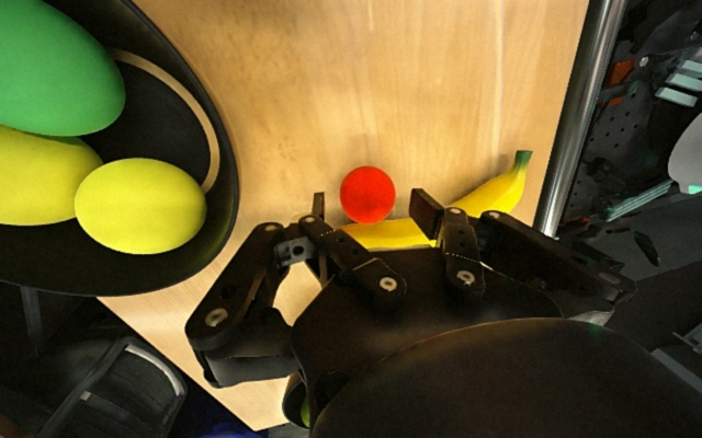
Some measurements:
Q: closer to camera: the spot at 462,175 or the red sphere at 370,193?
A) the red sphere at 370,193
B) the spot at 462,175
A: A
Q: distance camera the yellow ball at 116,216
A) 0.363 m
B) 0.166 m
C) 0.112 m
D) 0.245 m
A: C
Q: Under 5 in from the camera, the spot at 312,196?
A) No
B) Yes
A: A
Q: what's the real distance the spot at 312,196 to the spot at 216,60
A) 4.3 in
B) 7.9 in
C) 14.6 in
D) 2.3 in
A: A
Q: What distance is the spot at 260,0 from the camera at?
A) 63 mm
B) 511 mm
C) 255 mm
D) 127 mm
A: D
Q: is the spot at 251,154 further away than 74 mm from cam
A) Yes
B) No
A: A
